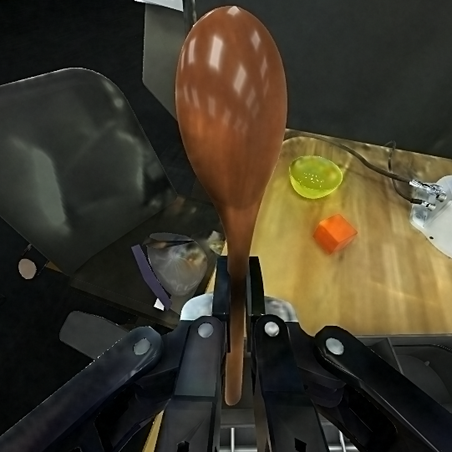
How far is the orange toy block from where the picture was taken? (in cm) 41.2 cm
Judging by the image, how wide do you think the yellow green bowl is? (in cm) 12.3 cm
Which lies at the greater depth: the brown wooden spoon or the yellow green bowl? the yellow green bowl
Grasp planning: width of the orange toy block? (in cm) 6.8 cm
